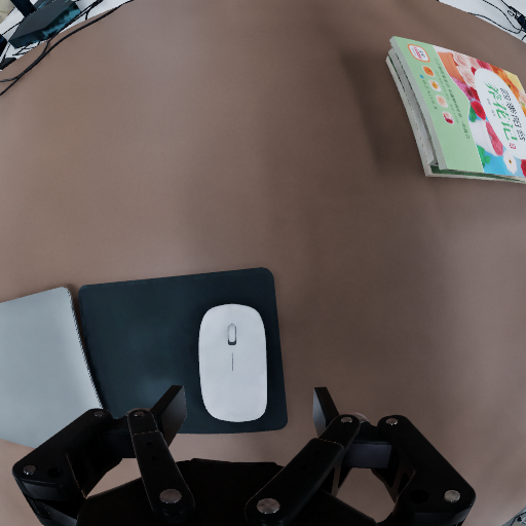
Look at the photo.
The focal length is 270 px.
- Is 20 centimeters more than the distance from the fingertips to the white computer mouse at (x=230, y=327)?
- Yes.
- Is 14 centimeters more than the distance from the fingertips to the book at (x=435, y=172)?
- No.
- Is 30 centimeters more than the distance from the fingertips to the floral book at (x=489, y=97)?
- No.
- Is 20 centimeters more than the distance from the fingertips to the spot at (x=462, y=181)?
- No.
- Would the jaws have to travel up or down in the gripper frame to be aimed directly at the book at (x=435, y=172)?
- Up.
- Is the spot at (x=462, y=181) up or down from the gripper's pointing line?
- Up.
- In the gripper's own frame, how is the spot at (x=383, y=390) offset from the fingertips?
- Right by 13.0 centimeters, then down by 4.9 centimeters, then forward by 9.4 centimeters.
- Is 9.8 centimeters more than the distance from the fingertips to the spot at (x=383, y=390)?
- No.
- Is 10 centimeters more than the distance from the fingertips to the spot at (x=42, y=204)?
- No.
